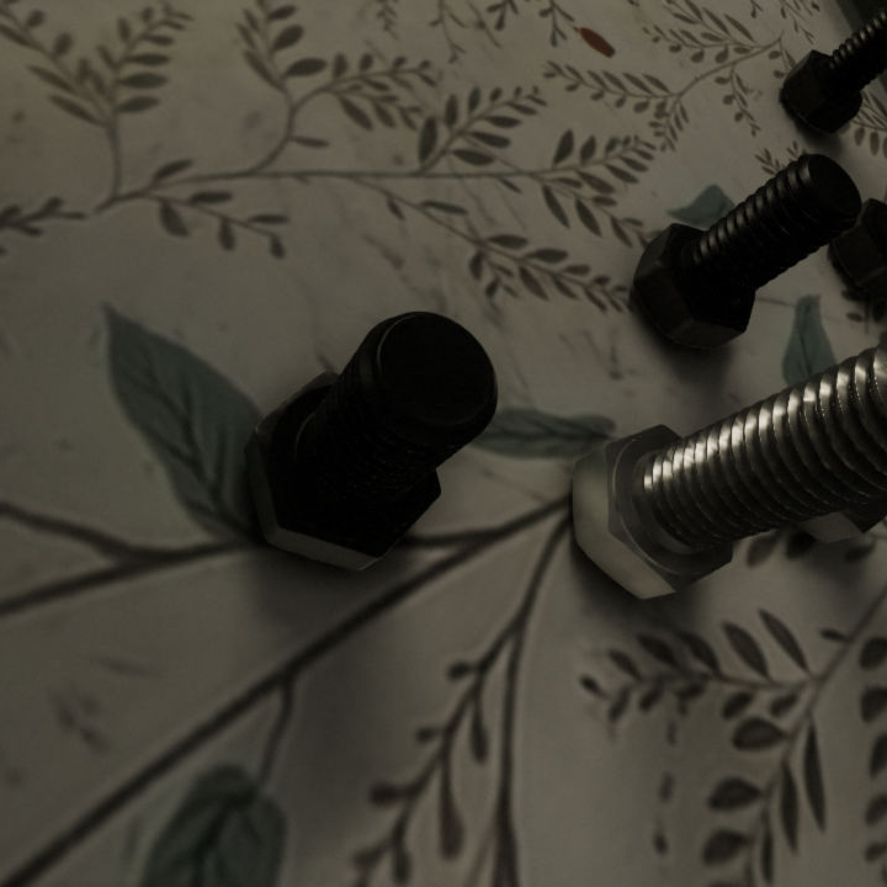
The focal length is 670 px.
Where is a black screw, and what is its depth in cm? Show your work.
Location: (333, 498)
Edges: (312, 380), (434, 502)
Size in pixels = sqrt((434 - 312)^2 + (502 - 380)^2) = 173 px
Actual size ≈ 2.2 cm
Distance from the camera = focal length * actual size / size in pixels = 670 * 2.2 / 173 = 8.5 cm
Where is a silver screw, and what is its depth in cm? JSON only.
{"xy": [805, 433], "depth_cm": 7.5}
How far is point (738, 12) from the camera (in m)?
0.19
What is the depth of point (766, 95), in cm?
18.3
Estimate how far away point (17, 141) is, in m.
0.09
